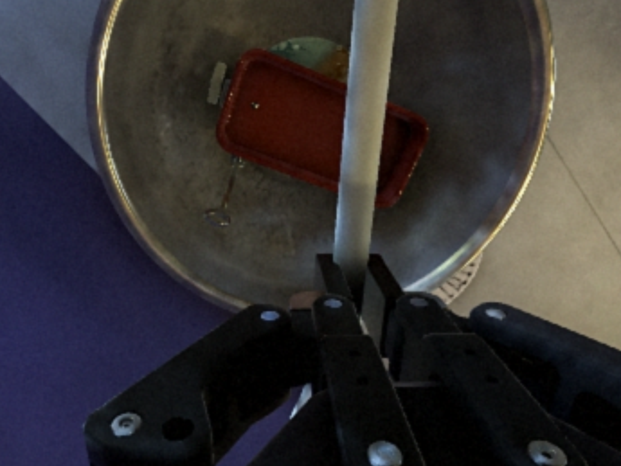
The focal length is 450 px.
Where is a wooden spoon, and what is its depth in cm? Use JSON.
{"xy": [368, 144], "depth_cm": 13.5}
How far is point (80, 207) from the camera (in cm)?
30.2
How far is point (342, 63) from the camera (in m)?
0.249
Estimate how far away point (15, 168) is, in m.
0.274
